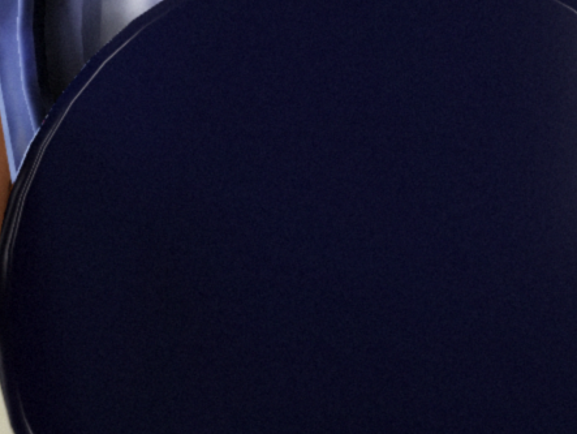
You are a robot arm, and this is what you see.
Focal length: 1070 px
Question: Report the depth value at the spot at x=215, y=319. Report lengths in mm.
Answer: around 61 mm

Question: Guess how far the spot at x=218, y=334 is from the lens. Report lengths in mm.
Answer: around 61 mm

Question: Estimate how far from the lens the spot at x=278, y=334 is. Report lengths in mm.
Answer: around 61 mm

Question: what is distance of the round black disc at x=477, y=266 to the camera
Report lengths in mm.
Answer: around 61 mm

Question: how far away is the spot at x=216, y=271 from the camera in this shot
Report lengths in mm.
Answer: around 62 mm

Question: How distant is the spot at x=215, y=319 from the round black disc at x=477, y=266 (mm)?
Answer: around 15 mm

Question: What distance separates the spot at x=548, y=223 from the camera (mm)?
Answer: around 61 mm

